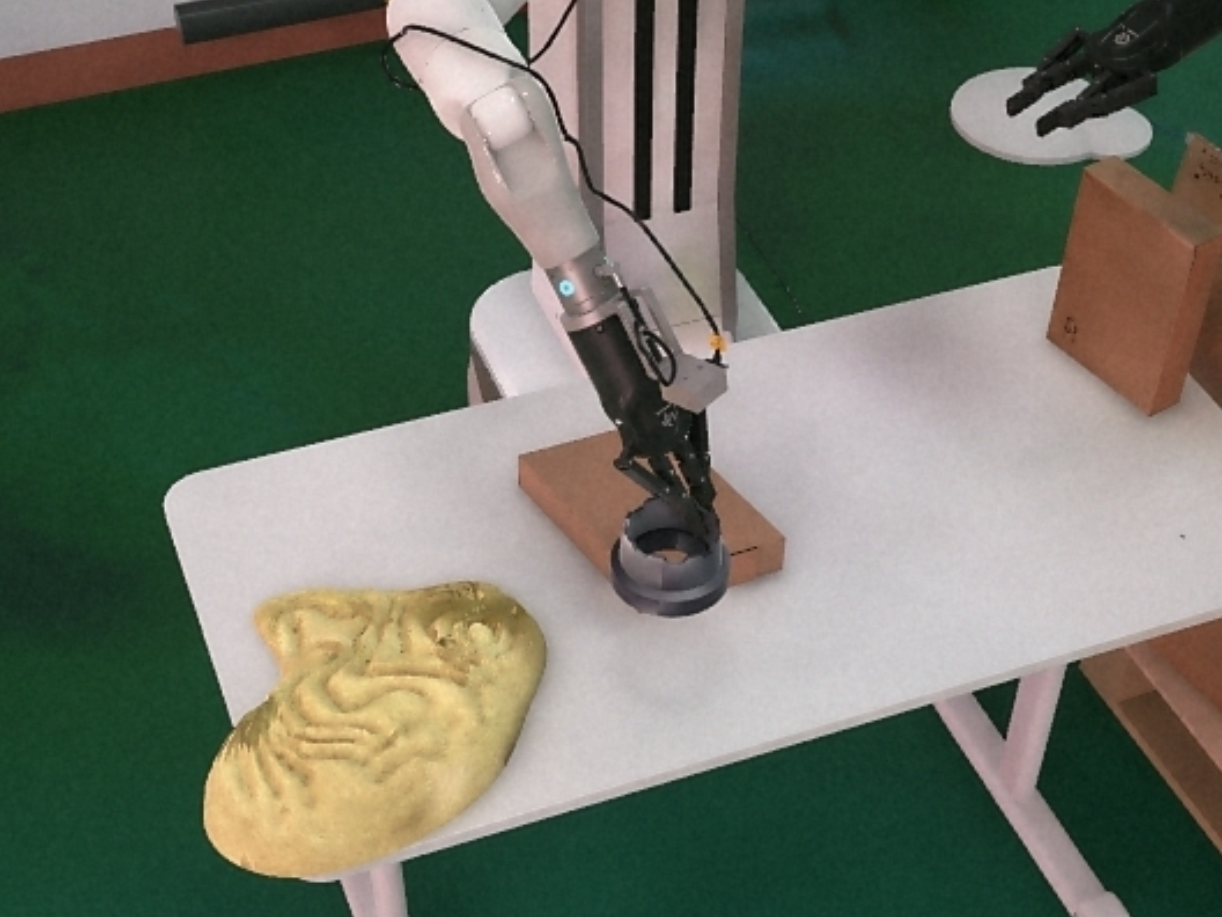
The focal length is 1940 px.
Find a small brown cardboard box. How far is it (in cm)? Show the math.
Pixel: (1109, 290)
Opposite edges: (1103, 381), (1159, 187)
Size in pixels = √((1159 - 1103)² + (381 - 187)²) = 202 px
Physical size ≈ 24.5 cm
Depth = focal length × physical size / size in pixels = 1940 × 24.5 / 202 = 235.3 cm
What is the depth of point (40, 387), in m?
3.389
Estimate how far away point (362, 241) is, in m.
3.684
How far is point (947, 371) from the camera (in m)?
2.324
